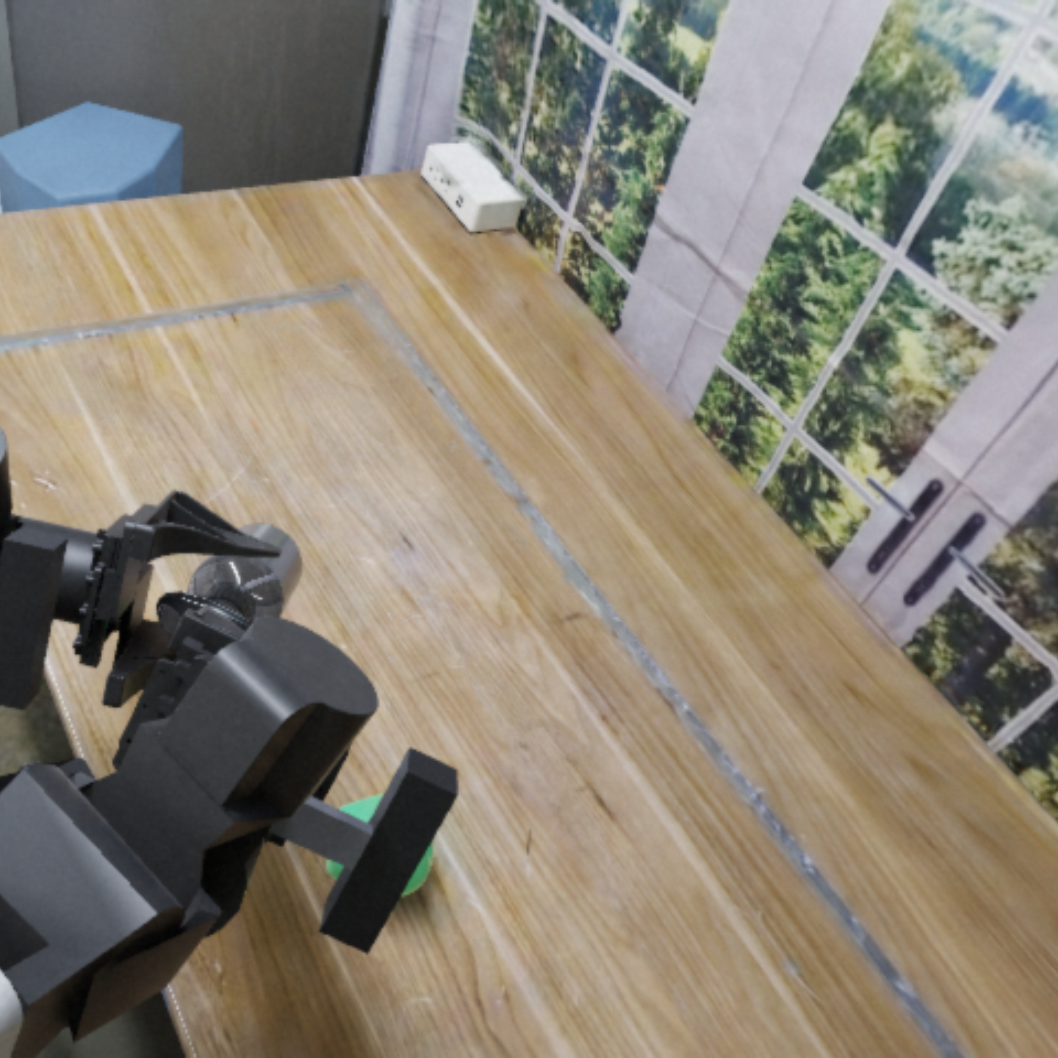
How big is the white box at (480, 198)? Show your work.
Actual span ≈ 14.9 cm
Opposite edges: (435, 145), (506, 228)
Apparent span = √((506 − 435)² + (228 − 145)²) = 109 px
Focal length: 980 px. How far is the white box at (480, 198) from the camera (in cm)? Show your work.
Depth = focal length × actual span ÷ apparent span = 980 × 14.9 ÷ 109 = 134.0 cm
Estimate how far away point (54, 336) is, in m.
0.998
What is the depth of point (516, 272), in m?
1.247
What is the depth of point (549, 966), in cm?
69.7
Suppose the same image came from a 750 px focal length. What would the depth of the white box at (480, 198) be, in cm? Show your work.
Depth = focal length × actual span ÷ apparent span = 750 × 14.9 ÷ 109 = 102.5 cm
